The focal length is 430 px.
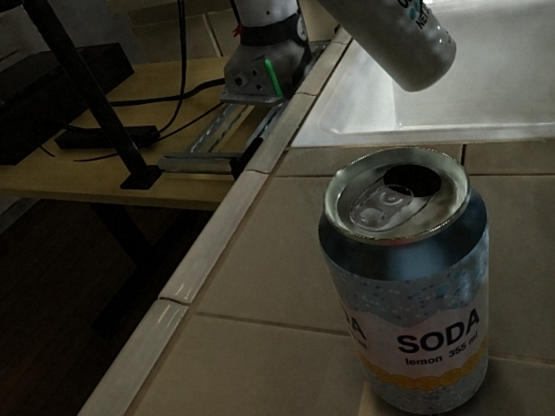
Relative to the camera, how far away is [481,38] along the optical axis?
61.8 centimetres

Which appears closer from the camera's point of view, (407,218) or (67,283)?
(407,218)

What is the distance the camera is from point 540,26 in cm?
57.7

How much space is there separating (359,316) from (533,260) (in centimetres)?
15.2

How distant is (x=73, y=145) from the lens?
3.529ft

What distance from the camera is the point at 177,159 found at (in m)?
0.83

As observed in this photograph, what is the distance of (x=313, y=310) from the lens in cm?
28.0

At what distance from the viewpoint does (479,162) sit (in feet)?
1.11

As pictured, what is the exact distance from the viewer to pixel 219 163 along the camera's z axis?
0.78 meters

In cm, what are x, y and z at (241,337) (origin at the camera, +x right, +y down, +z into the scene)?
(-2.2, 8.3, 28.2)

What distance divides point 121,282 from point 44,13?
4.348 feet

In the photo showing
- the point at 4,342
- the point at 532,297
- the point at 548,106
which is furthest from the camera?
the point at 4,342

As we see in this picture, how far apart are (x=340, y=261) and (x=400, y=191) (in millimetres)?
35

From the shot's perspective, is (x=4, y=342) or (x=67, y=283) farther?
(x=67, y=283)

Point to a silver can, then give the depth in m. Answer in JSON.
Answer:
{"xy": [403, 55], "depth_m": 0.334}

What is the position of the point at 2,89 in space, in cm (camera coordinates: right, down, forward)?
(-71.8, -31.3, 121.4)

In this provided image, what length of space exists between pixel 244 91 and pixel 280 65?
0.11 m

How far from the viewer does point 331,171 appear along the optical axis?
39.0 centimetres
